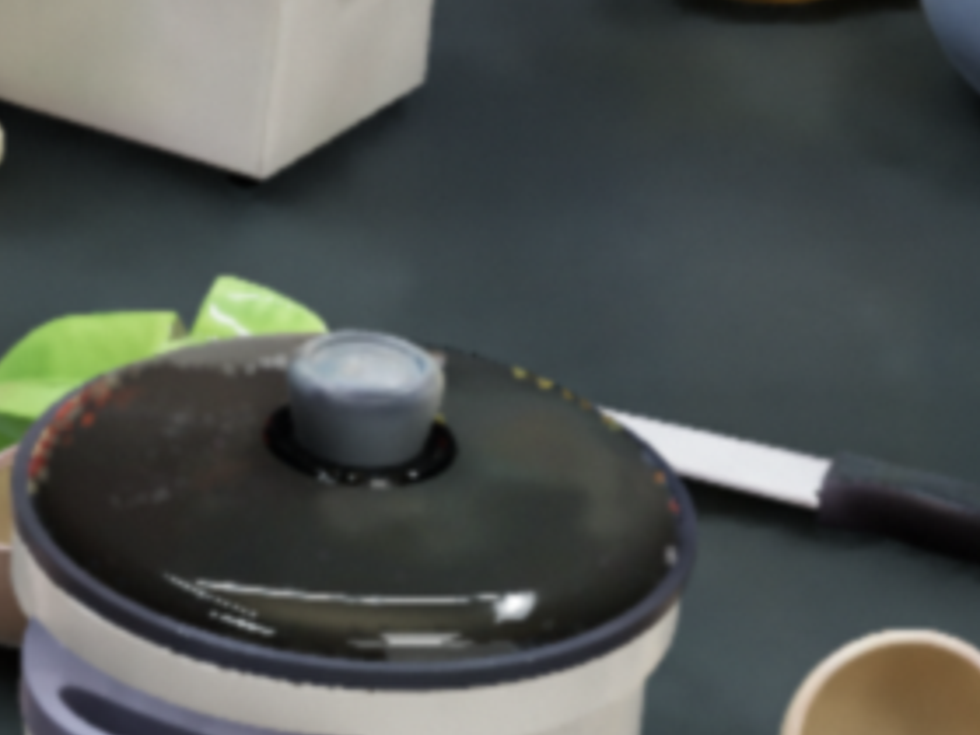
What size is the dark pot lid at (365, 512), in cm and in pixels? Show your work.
Actual span ≈ 11.6 cm
Endpoints: (10, 512), (695, 512)
Span in the image = 695 - 10 = 685 px
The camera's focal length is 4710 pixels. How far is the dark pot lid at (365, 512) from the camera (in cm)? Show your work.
Distance = focal length * actual span / span in the image = 4710 * 11.6 / 685 = 79.8 cm
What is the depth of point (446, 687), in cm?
75.3
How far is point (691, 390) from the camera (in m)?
0.989
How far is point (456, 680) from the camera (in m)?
0.753
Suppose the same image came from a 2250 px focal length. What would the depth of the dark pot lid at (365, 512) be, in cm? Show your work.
Distance = focal length * actual span / span in the image = 2250 * 11.6 / 685 = 38.1 cm
